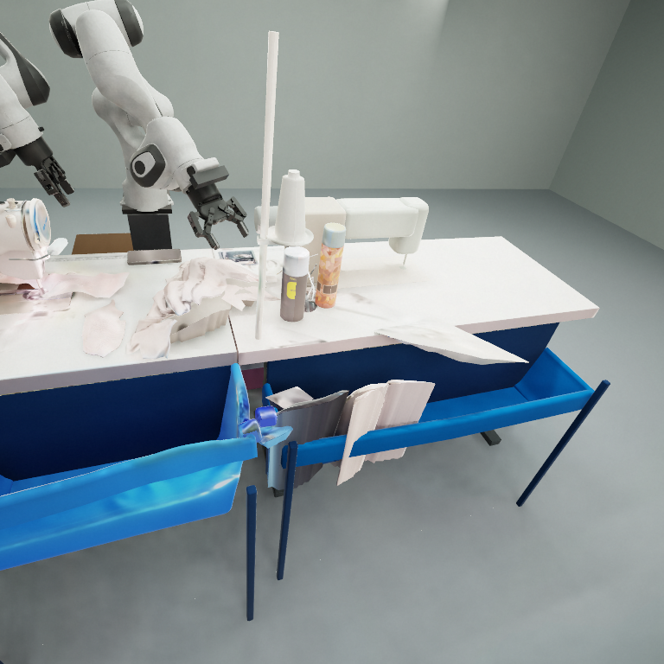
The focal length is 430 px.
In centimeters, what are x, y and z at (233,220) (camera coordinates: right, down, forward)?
(-25.7, -29.1, 111.5)

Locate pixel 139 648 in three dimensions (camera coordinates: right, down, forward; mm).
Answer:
(-530, 870, 1171)

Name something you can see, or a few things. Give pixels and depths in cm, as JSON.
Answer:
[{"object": "pale pink crumpled fabric", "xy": [210, 284], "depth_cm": 107.8}, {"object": "brown-grey spray can", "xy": [295, 285], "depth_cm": 108.5}, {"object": "blue fabric trough", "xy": [172, 430], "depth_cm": 112.7}, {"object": "pale pink fabric scrap", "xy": [105, 340], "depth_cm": 98.9}]

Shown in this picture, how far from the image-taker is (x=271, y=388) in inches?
45.33

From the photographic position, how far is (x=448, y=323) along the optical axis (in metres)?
1.210

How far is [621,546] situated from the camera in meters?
1.582

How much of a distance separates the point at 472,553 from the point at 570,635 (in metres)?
0.344

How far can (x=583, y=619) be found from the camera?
1367mm

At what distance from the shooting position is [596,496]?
68.67 inches

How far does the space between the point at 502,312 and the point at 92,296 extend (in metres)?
1.191

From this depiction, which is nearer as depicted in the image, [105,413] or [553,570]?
[105,413]

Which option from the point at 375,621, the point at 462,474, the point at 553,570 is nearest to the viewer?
the point at 375,621

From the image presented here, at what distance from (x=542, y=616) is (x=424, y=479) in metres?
0.558

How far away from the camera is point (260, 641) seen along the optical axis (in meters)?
1.215

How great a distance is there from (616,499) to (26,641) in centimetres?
208.6

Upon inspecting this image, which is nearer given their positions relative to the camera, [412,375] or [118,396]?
[118,396]

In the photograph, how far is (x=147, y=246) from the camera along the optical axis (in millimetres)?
1643

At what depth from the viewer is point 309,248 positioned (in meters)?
1.243
